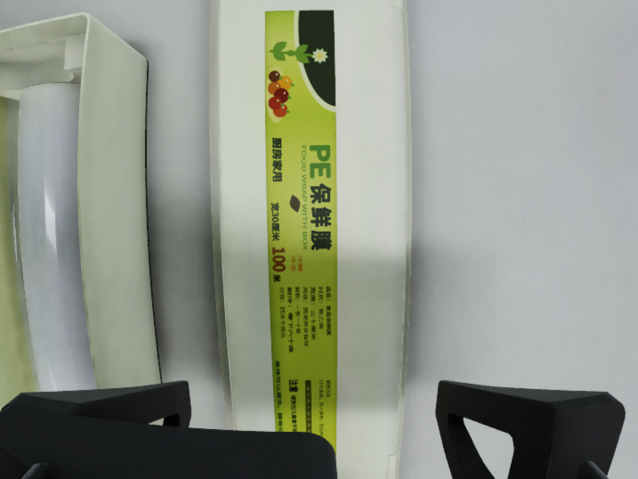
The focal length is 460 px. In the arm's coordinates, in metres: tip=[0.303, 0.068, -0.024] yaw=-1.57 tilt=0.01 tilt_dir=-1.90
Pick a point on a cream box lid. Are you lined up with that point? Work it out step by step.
Cream box lid: at (279, 318)
Where the gripper would land: (312, 359)
Offset right in the image ≈ -0.013 m
Offset up in the image ≈ 0.019 m
Image right, in the arm's axes = (cos(yaw), sin(yaw)) = (cos(-1.57), sin(-1.57)) = (0.001, -1.000)
Image up, in the arm's axes = (-sin(yaw), cos(yaw)) = (1.000, 0.001)
Move = offset right · image right + offset up · image up = -0.013 · (0.001, -1.000) + 0.019 · (1.000, 0.001) = (0.019, 0.013) m
Target = tip + move = (0.303, 0.068) + (0.019, 0.013) = (0.322, 0.081) m
Length of the move = √(0.019² + 0.013²) = 0.023 m
Lined up (within 0.02 m)? 0.023 ≥ 0.02, so no
